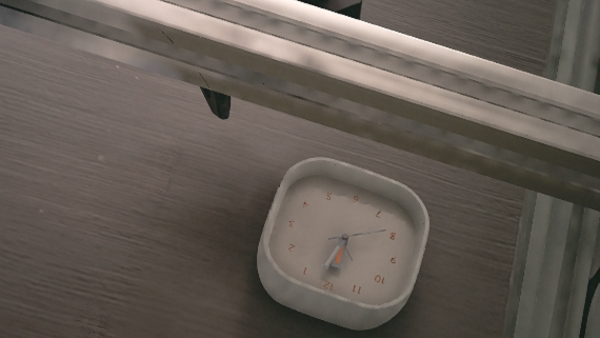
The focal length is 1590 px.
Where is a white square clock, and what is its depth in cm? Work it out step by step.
Position in the image: (318, 246)
Opposite edges: (266, 218), (418, 269)
Apparent size = √((418 - 266)² + (269 - 218)²) = 160 px
Real size ≈ 9.6 cm
Depth = focal length × real size / apparent size = 1590 × 9.6 / 160 = 95.4 cm
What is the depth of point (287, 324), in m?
0.967
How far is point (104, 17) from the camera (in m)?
0.568
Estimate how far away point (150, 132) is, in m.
1.029
